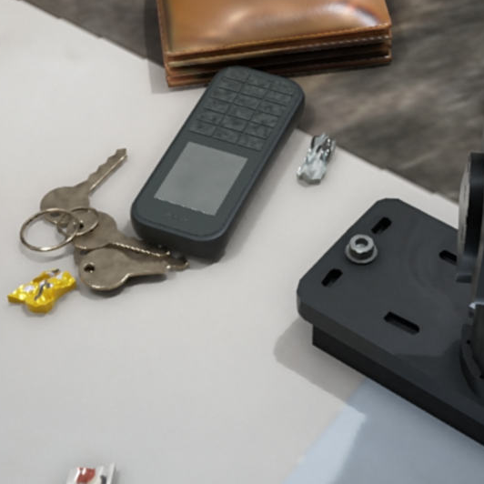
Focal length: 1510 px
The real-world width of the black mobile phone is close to 0.047 m.
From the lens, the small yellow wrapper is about 0.632 m away.
